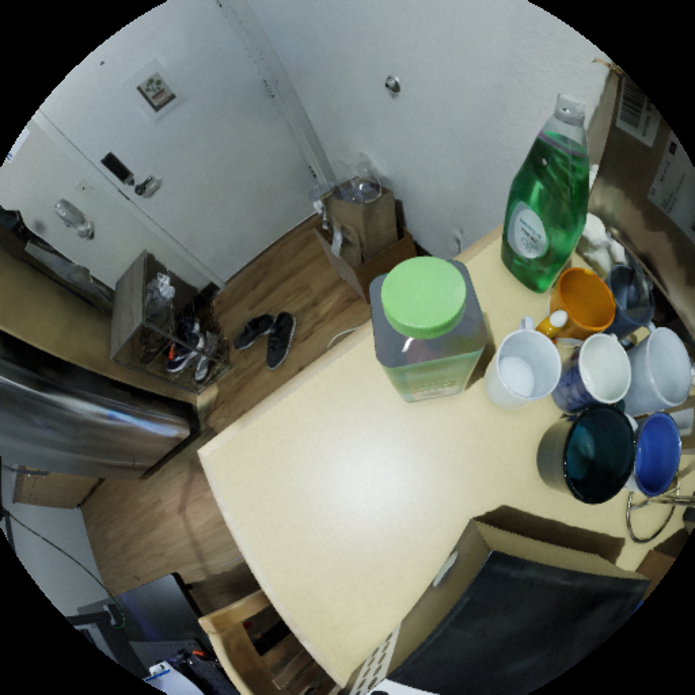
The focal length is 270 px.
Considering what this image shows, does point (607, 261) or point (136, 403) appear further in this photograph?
point (136, 403)

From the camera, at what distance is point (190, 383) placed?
4.905 feet

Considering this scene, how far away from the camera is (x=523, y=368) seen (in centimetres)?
30.2

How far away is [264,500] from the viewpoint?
346mm

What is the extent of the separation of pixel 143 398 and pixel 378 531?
4.266 ft

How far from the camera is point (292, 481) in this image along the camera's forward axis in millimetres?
346

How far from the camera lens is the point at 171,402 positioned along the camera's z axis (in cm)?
124.0

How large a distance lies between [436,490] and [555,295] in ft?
0.907

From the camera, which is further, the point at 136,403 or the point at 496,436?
the point at 136,403

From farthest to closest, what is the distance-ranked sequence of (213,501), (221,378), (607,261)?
(221,378) → (213,501) → (607,261)

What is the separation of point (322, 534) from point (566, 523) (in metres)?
0.331

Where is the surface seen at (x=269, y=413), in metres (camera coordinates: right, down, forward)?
(-0.120, 0.102, 0.396)

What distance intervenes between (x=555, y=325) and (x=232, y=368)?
1505mm

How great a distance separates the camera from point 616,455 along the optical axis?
0.575 ft

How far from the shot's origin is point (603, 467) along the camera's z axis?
0.192m

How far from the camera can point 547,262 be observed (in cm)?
26.6

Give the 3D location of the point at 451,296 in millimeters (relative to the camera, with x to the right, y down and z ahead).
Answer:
(68, -33, 164)
